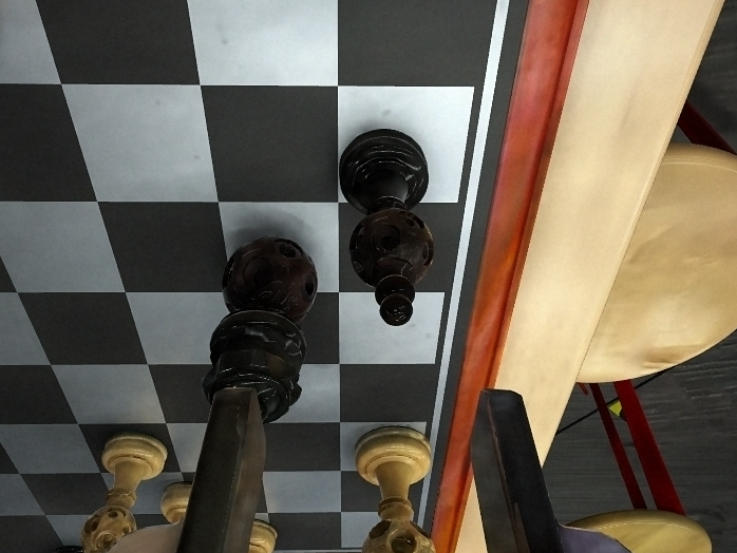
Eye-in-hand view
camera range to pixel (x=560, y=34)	0.167 meters
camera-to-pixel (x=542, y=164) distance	0.198 meters
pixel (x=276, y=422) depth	0.272 meters
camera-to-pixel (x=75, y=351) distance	0.240 meters
